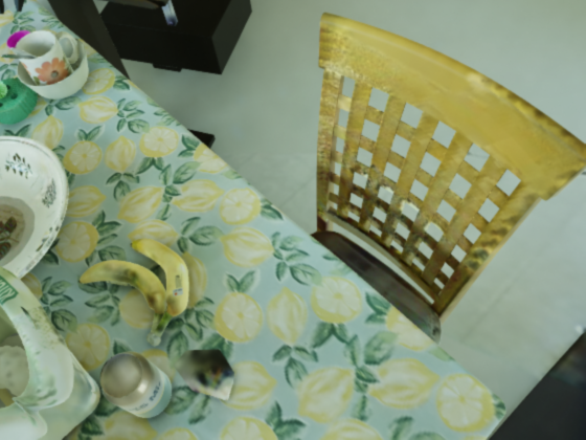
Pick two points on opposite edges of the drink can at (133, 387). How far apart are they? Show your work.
Real span ≈ 6.7 cm
Edges: (123, 409), (148, 359)
Span in the image = √((148 - 123)² + (409 - 359)²) = 56 px
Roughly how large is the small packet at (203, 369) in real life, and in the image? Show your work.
Real span ≈ 9.2 cm
Edges: (175, 361), (234, 378)
Span in the image = √((234 - 175)² + (378 - 361)²) = 61 px
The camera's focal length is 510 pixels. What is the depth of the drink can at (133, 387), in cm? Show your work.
Distance = focal length · real span / span in the image = 510 · 6.7 / 56 = 61.0 cm
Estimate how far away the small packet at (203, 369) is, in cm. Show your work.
Distance = focal length · real span / span in the image = 510 · 9.2 / 61 = 76.9 cm
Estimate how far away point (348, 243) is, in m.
1.14
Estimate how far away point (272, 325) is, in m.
0.76
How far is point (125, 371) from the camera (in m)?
0.64
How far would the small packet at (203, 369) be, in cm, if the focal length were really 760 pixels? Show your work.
Distance = focal length · real span / span in the image = 760 · 9.2 / 61 = 114.6 cm
